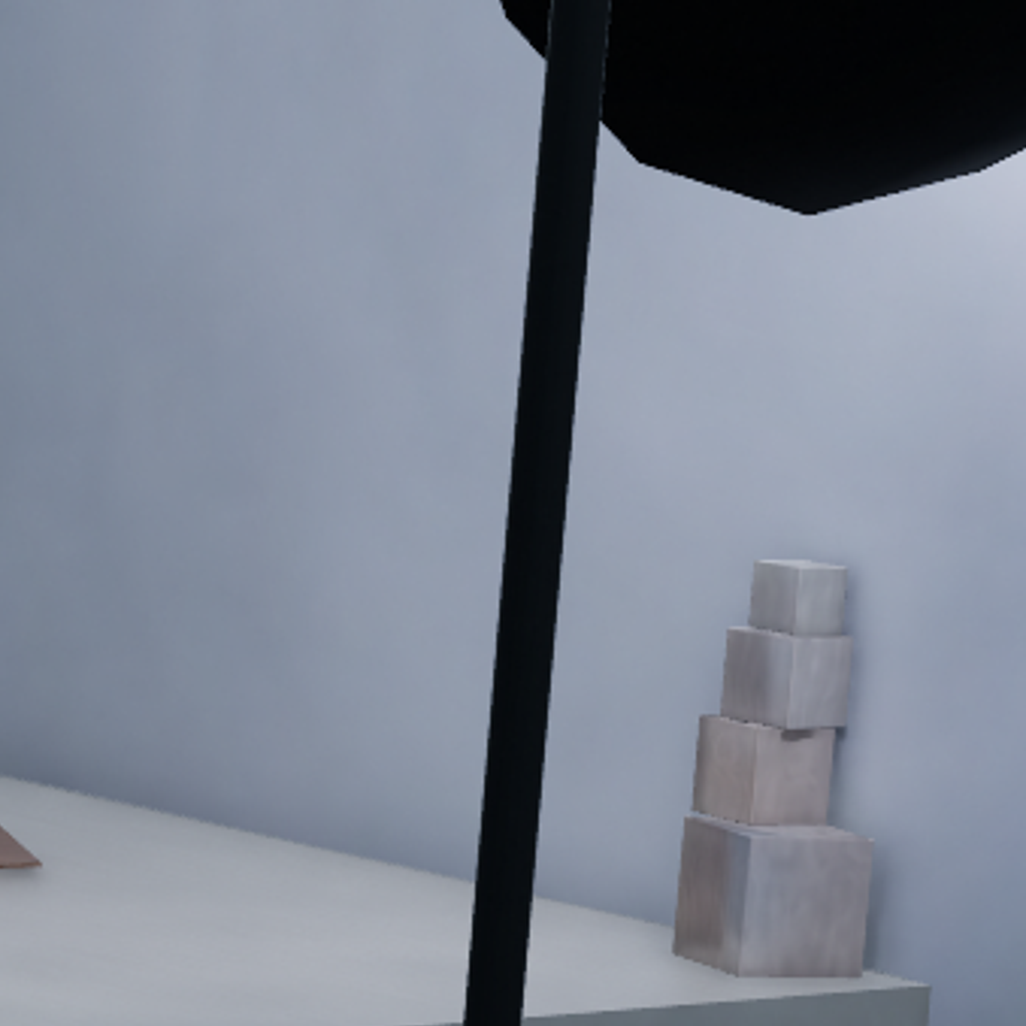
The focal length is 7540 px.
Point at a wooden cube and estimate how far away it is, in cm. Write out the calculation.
Pixel: (724, 885)
Edge pixels: (678, 891), (868, 908)
Apparent size = √((868 − 678)² + (908 − 891)²) = 191 px
True size ≈ 10.9 cm
Distance from the camera = focal length × true size / apparent size = 7540 × 10.9 / 191 = 430.3 cm
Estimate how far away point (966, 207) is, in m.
4.196
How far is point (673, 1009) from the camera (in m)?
4.065
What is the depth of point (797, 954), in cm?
420.6
